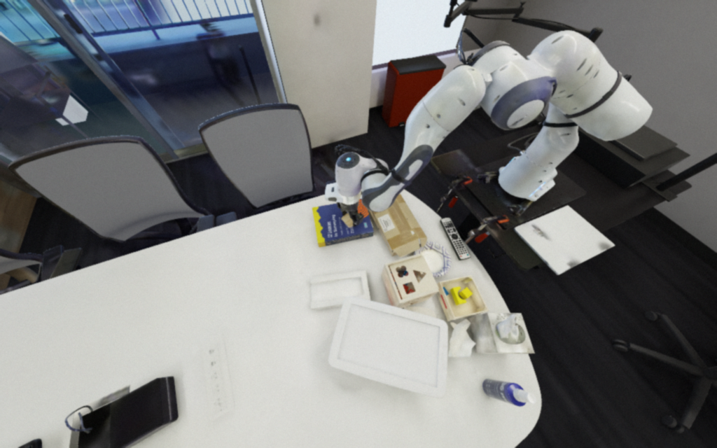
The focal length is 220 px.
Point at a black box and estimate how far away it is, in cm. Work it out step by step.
Pixel: (141, 423)
Endpoints: (130, 392), (153, 433)
Apparent span = √((153 − 130)² + (433 − 392)²) = 47 px
Real span ≈ 13.2 cm
Distance = focal length × real span ÷ apparent span = 220 × 13.2 ÷ 47 = 61.8 cm
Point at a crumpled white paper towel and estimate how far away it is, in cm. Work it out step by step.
Pixel: (457, 341)
Endpoints: (461, 357), (463, 319)
Apparent span = √((463 − 461)² + (357 − 319)²) = 38 px
Real span ≈ 12.6 cm
Distance = focal length × real span ÷ apparent span = 220 × 12.6 ÷ 38 = 72.9 cm
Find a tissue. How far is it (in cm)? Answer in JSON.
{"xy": [503, 330], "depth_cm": 63.8}
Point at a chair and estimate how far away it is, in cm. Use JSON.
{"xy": [99, 186], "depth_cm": 96.7}
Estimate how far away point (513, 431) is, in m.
0.65
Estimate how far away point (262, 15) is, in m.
1.48
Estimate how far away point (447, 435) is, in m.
0.64
